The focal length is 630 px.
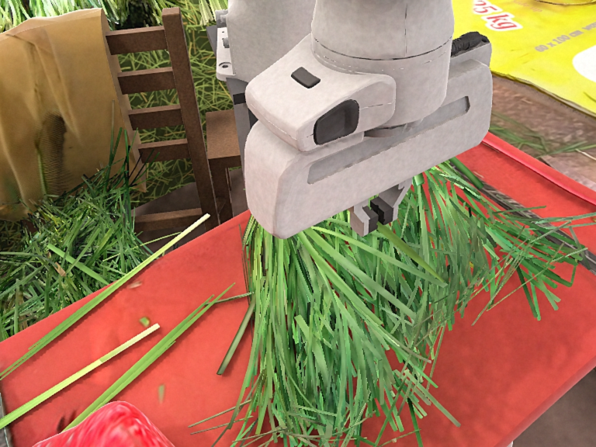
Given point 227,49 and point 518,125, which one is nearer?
point 227,49

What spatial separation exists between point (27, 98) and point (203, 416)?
566 millimetres

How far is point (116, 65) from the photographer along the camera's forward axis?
934mm

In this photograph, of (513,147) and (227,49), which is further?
(227,49)

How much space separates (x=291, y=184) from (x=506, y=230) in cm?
34.3

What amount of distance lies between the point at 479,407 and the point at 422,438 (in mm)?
56

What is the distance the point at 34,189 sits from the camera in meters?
0.963

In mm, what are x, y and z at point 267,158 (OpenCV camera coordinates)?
(-19, -41, 392)

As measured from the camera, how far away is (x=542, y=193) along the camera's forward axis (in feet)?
2.318

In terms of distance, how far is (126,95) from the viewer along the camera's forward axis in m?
0.984

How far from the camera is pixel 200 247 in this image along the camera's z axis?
0.668m

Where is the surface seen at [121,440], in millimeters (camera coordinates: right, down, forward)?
(-121, 149, 430)

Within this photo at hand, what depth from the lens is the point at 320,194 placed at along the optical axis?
0.418 meters

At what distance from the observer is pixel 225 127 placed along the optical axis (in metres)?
1.172

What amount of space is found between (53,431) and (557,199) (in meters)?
0.559

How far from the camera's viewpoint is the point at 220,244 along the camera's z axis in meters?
0.669

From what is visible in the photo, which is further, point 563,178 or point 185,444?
point 563,178
